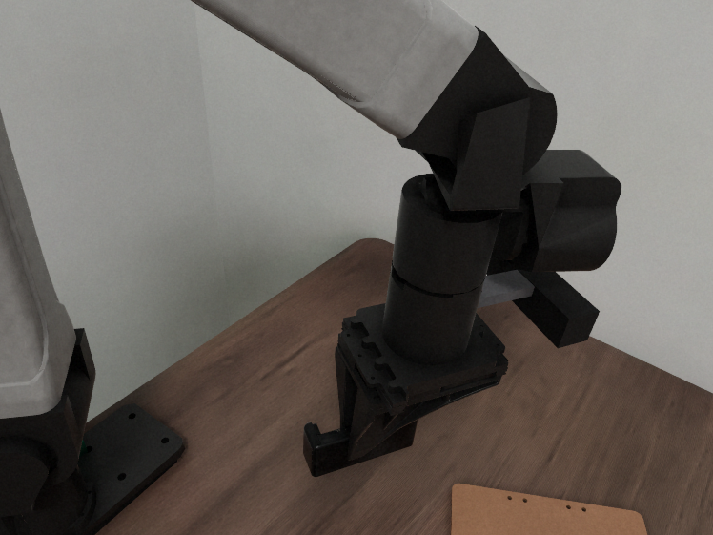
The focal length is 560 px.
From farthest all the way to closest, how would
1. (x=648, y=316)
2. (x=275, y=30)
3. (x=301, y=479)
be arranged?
(x=648, y=316)
(x=301, y=479)
(x=275, y=30)

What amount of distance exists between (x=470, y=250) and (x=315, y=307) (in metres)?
0.338

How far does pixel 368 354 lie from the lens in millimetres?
359

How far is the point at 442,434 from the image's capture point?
489 mm

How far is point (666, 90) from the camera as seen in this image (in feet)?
1.495

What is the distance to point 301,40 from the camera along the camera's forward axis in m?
0.222

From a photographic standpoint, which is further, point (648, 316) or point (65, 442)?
point (648, 316)

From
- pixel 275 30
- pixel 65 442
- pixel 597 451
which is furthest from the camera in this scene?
pixel 597 451

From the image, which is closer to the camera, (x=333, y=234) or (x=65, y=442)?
(x=65, y=442)

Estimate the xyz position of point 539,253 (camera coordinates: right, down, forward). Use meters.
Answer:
(0.102, -0.008, 0.310)

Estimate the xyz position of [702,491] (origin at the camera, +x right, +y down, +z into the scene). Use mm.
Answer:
(286, 184, 455)

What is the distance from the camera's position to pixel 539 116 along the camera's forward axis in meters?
0.255

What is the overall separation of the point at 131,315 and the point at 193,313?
12.9 cm

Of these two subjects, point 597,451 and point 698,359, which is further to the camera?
point 698,359

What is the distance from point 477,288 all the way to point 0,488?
0.944 ft

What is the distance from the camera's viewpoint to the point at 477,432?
0.492 metres

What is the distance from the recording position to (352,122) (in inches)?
26.53

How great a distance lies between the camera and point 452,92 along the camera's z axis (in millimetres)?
239

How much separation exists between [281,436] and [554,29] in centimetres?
42.3

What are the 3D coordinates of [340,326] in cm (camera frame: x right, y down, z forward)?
(-1.6, 6.2, 59.4)

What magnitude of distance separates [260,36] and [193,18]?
2.000 ft

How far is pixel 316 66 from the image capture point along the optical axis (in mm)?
229

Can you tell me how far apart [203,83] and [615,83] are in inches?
21.97
